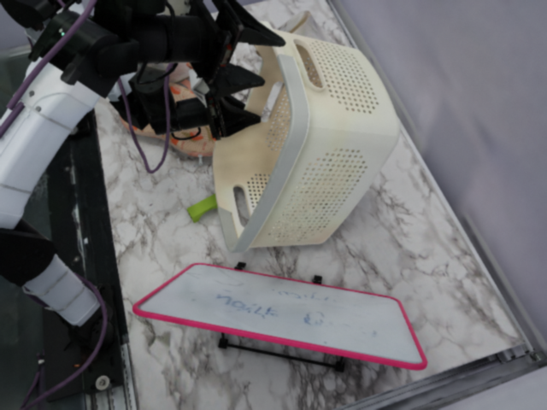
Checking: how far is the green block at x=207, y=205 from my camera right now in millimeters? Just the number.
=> 982
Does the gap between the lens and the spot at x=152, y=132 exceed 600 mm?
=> yes
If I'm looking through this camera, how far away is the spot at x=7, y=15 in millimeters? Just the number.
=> 1213
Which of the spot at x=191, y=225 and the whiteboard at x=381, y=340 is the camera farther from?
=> spot at x=191, y=225
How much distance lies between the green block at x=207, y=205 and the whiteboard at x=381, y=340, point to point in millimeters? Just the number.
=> 488
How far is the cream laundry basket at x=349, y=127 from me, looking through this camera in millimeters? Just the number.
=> 660
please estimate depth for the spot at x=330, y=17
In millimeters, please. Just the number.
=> 1301
